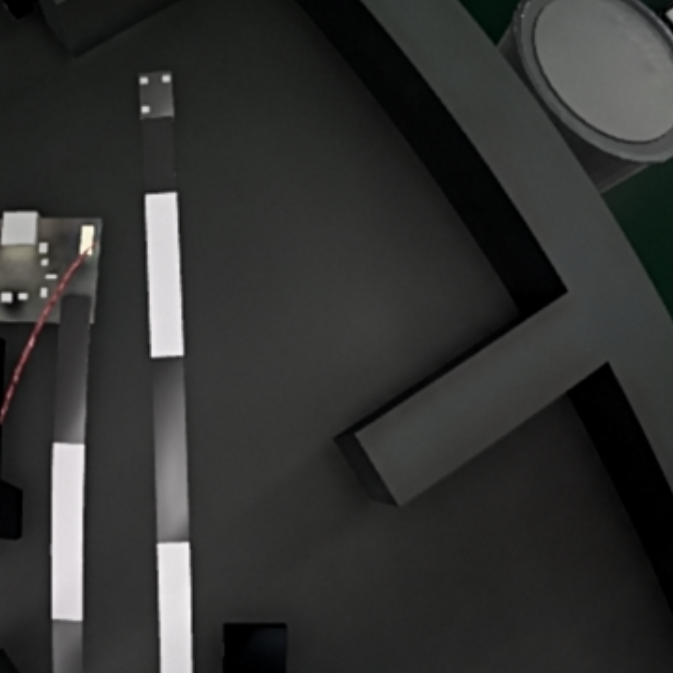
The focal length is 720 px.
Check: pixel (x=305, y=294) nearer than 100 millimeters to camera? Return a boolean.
false
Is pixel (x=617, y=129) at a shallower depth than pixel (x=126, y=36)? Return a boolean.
false
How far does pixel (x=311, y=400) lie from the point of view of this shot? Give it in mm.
146 millimeters, roughly.
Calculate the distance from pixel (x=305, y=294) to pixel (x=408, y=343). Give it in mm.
Roughly 24 millimeters.
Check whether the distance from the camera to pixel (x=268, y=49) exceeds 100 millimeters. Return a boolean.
true
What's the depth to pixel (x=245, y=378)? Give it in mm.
The camera is 145 millimeters from pixel (x=245, y=378).
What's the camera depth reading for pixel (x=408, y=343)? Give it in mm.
Roughly 151 millimeters from the viewpoint.
